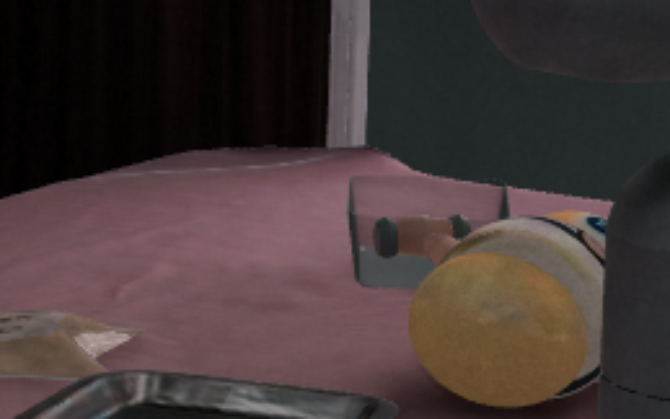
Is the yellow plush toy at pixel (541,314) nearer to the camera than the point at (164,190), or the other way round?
It looks like the yellow plush toy at pixel (541,314) is nearer.
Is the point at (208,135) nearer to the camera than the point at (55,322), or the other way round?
It looks like the point at (55,322) is nearer.
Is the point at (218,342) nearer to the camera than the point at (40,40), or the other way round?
It looks like the point at (218,342) is nearer.
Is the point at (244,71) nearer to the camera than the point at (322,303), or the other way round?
It looks like the point at (322,303) is nearer.
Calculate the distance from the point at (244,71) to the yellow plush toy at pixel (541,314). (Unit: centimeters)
My estimate is 88 centimetres.
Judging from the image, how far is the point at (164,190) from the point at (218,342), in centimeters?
roughly 42 centimetres
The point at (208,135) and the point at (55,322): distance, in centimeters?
~74 centimetres
